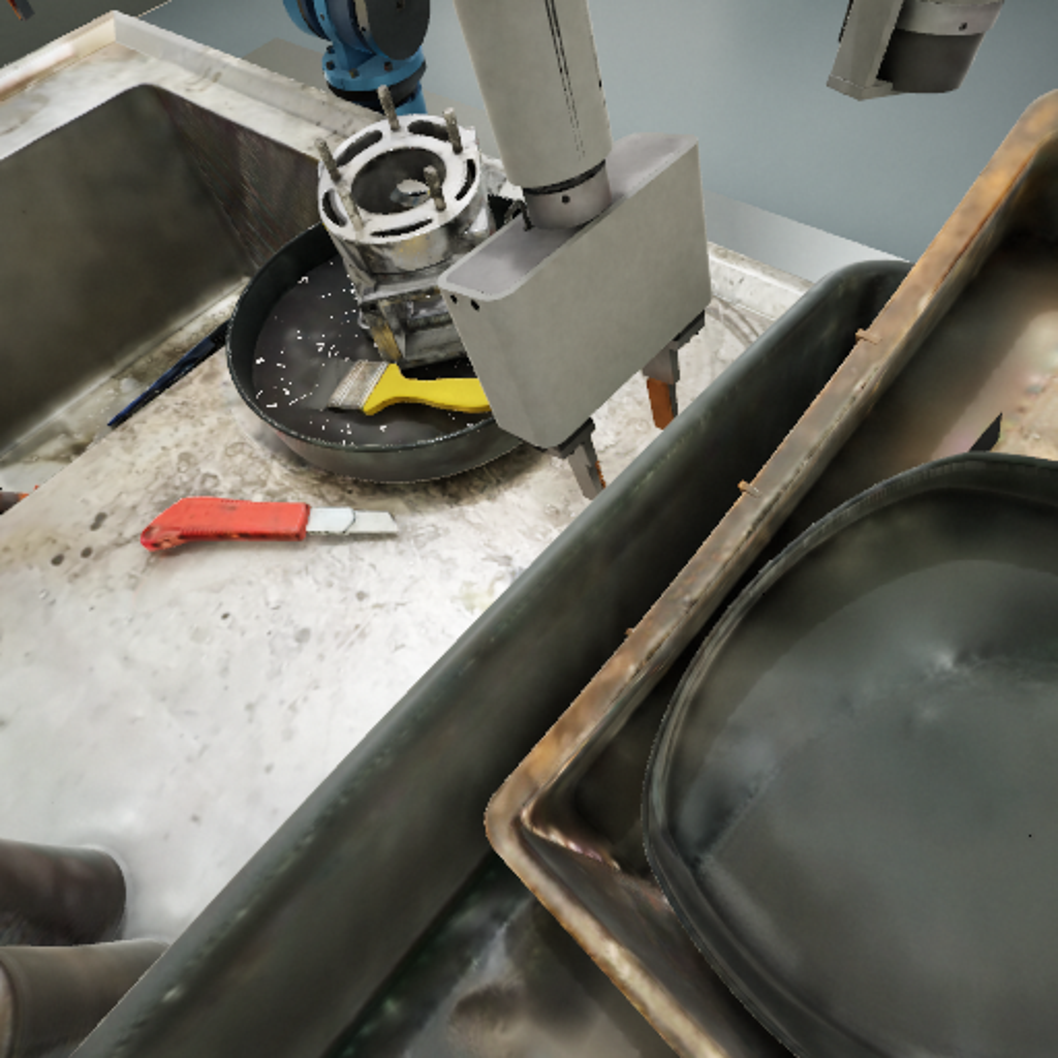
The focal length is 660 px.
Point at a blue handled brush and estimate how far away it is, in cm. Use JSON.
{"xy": [207, 344], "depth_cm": 97.5}
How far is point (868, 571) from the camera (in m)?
0.292
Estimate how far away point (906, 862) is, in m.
0.266
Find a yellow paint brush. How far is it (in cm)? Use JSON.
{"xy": [375, 387], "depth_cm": 46.8}
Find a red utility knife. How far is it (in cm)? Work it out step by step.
Pixel: (182, 523)
Edges: (146, 525), (369, 510)
Size in pixels = sqrt((369 - 146)^2 + (525 - 510)^2) = 224 px
Real size: about 15.5 cm
Distance = focal length * real size / size in pixels = 660 * 15.5 / 224 = 45.7 cm
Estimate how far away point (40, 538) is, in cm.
47.5
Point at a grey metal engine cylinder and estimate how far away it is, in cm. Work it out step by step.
Pixel: (397, 249)
Edges: (333, 240), (489, 207)
Size in pixels = sqrt((489 - 333)^2 + (240 - 207)^2) = 159 px
Real size: about 10.7 cm
Distance = focal length * real size / size in pixels = 660 * 10.7 / 159 = 44.4 cm
